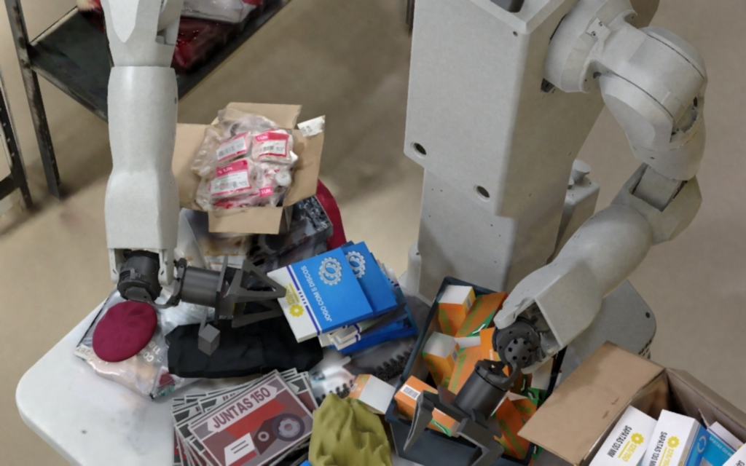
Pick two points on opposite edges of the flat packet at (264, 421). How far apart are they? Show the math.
Physical size ≈ 16.1 cm
Edges: (209, 455), (299, 400)
Size in pixels = √((299 - 209)² + (455 - 400)²) = 105 px
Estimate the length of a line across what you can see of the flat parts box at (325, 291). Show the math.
Physical size ≈ 12.6 cm
Edges: (282, 308), (357, 280)
Size in pixels = √((357 - 282)² + (308 - 280)²) = 80 px
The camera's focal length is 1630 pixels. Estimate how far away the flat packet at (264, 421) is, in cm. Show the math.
Distance from the camera = focal length · physical size / size in pixels = 1630 · 16.1 / 105 = 249.9 cm
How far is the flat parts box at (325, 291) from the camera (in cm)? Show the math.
Distance from the camera = focal length · physical size / size in pixels = 1630 · 12.6 / 80 = 256.7 cm
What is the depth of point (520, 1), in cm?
201.1
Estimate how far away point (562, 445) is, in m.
2.261
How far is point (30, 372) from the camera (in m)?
2.616
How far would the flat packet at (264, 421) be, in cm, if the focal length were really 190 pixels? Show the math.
Distance from the camera = focal length · physical size / size in pixels = 190 · 16.1 / 105 = 29.1 cm
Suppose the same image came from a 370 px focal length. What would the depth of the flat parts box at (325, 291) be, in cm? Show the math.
Distance from the camera = focal length · physical size / size in pixels = 370 · 12.6 / 80 = 58.3 cm
